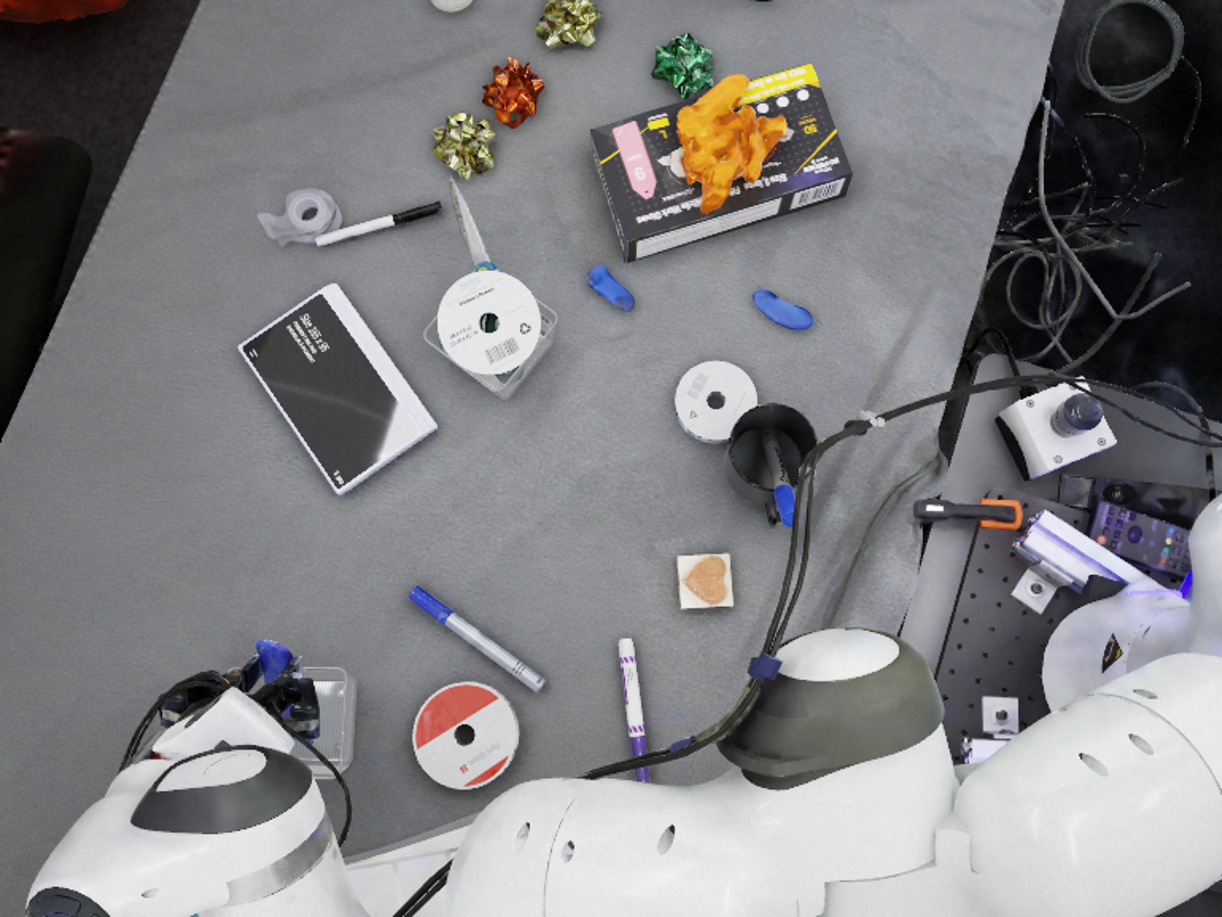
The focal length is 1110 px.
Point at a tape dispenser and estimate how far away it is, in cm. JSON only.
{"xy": [312, 230], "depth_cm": 116.6}
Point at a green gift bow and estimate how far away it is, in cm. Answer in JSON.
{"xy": [670, 67], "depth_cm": 121.2}
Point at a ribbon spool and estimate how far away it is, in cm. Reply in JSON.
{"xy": [522, 309], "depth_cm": 106.5}
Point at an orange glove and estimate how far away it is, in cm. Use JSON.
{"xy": [712, 134], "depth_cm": 109.8}
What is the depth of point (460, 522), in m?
1.121
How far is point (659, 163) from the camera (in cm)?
113.1
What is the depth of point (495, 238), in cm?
118.1
